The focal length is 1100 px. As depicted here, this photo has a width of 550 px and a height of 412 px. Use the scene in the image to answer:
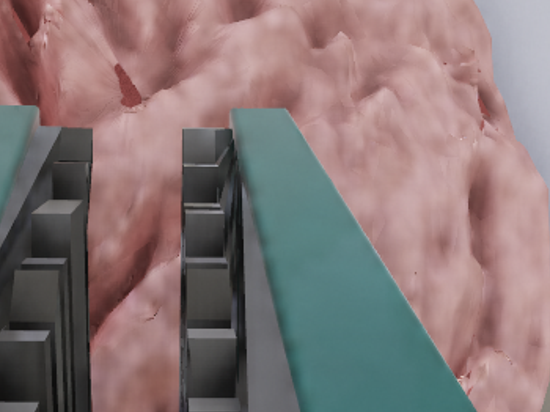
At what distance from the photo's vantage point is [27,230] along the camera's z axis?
2.12 inches

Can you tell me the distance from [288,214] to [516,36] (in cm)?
9.6

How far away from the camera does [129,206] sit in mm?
99

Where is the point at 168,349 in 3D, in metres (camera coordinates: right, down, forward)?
(-0.009, 0.013, 0.097)

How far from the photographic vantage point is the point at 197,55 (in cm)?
10.4

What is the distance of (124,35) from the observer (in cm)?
10.5

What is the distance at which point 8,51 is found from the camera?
0.351ft

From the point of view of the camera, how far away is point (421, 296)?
0.10 metres

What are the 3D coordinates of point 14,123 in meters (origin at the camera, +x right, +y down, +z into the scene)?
(-0.017, -0.005, 0.071)

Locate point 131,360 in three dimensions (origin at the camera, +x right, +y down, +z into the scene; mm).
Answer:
(-13, 14, 95)

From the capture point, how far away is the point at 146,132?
0.10 metres

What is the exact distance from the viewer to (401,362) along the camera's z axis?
0.141 feet

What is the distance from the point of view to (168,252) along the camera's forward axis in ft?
0.34

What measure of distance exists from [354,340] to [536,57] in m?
0.11

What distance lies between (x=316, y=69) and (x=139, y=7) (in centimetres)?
1.8
